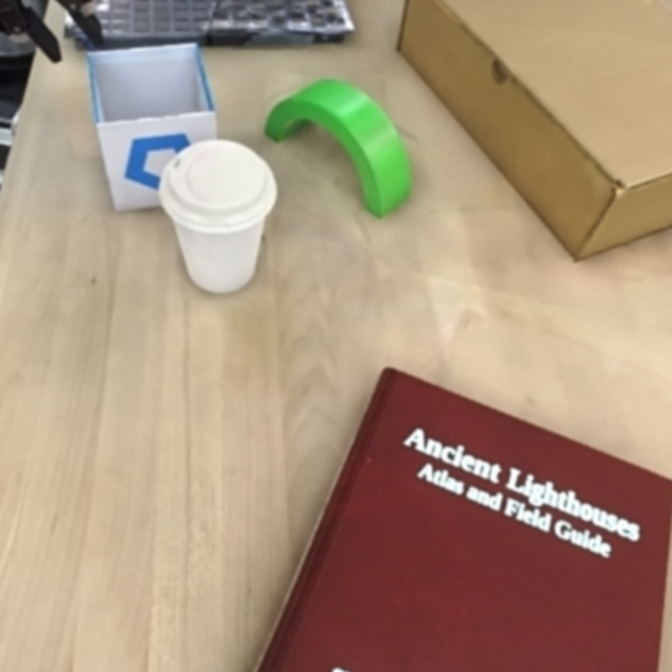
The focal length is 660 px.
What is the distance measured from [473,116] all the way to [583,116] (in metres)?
0.116

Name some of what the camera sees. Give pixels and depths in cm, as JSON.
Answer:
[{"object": "dark red book", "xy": [451, 539], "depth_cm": 39.3}, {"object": "green arch", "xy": [343, 98], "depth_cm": 55.3}, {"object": "brown cardboard box", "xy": [634, 75], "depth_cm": 59.2}]

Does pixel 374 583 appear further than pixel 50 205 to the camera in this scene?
No

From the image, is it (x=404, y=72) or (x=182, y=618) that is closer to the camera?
(x=182, y=618)

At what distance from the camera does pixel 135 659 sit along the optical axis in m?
0.370

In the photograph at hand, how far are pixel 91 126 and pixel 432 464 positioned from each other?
446mm

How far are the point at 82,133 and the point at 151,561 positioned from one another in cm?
40.4

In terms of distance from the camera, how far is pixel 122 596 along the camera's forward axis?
387 mm

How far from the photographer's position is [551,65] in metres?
0.587

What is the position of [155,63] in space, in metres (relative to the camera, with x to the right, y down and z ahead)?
(-0.153, -0.231, 0.544)

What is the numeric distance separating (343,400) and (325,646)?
174 mm

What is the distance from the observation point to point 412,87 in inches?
27.12

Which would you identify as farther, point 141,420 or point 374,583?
point 141,420

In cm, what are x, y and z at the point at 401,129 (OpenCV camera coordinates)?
(6.4, -20.3, 65.0)

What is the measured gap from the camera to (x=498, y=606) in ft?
1.233

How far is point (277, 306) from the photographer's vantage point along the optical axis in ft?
1.695

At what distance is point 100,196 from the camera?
558mm

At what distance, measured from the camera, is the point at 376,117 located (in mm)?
554
